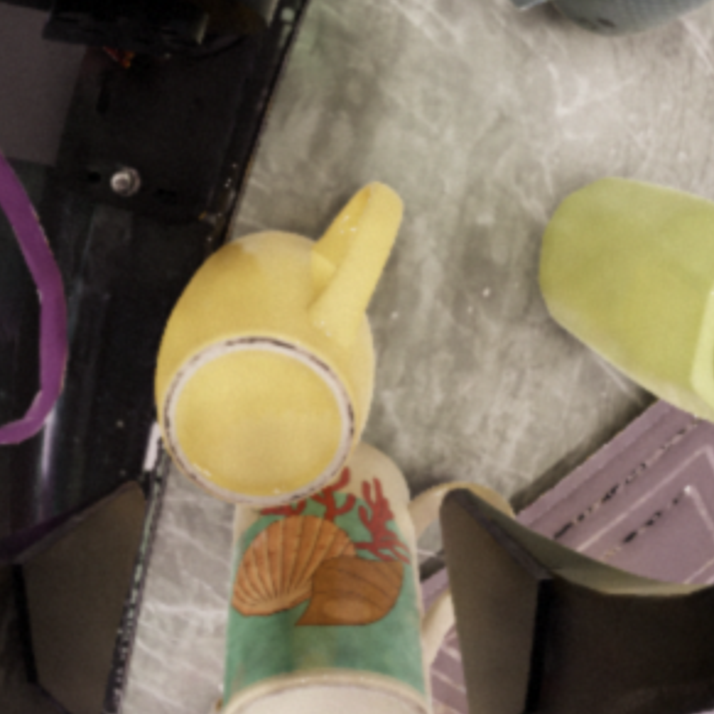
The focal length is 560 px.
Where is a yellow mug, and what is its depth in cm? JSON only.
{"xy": [231, 379], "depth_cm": 15.2}
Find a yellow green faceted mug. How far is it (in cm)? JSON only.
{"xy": [698, 295], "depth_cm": 13.5}
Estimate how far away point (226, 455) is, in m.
0.164
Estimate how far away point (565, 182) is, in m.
0.219
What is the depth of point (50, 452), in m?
0.283
